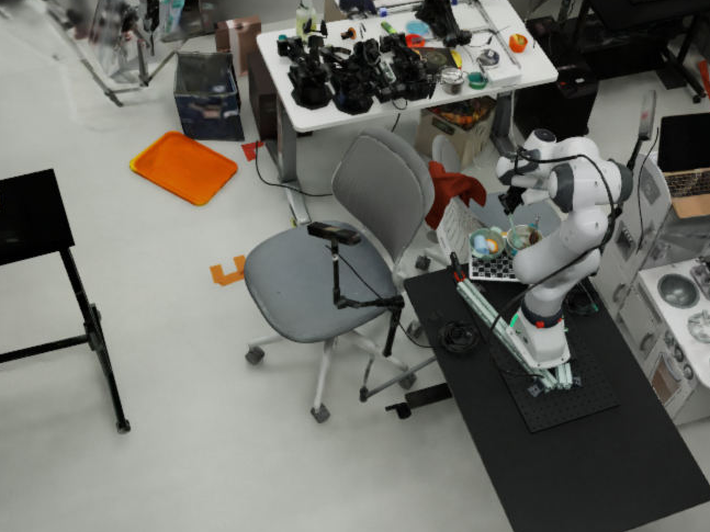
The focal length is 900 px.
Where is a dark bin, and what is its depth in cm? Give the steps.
Location: (202, 95)
Edges: (203, 51), (211, 140)
Size in the image = sqrt((211 - 203)^2 + (140 - 51)^2) = 89 px
Actual size: about 43.1 cm
Distance = focal length * actual size / size in the image = 900 * 43.1 / 89 = 435.8 cm
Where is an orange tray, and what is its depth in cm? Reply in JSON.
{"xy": [180, 158], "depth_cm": 419.9}
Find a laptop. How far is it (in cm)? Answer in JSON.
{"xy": [705, 163], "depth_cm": 330.0}
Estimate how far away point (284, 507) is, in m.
3.264
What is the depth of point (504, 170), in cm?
261.0
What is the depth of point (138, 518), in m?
3.189
